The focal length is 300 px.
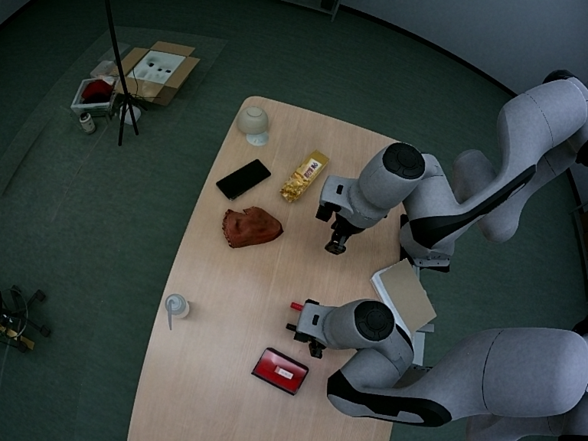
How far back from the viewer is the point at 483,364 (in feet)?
0.835

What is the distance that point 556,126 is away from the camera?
33.0 centimetres

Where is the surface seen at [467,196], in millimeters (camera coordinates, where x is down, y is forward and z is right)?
(-61, 658, 436)

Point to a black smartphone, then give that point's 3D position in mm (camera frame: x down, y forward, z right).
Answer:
(244, 174), at (-141, 900, -152)

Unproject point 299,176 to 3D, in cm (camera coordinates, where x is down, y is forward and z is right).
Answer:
(-13.4, 89.8, 1.8)

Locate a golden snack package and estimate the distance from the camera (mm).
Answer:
[295, 182], 887 mm

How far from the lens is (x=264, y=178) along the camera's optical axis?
2.991ft

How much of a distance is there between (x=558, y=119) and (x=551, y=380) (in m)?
0.392

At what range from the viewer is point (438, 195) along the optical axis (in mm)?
459

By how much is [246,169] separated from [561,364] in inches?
34.93

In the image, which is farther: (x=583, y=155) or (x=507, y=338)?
(x=583, y=155)

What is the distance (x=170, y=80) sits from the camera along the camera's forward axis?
5.621 feet

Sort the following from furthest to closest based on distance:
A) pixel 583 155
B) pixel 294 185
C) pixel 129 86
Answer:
pixel 129 86 > pixel 294 185 > pixel 583 155

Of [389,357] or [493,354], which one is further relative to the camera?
[389,357]

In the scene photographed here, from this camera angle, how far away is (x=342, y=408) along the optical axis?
1.387 feet

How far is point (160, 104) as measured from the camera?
1.855 meters

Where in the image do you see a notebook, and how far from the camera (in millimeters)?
(412, 311), 831 millimeters

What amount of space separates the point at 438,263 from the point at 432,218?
563 millimetres

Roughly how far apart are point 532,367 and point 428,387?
0.138 m

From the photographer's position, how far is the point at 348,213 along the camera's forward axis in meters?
0.540
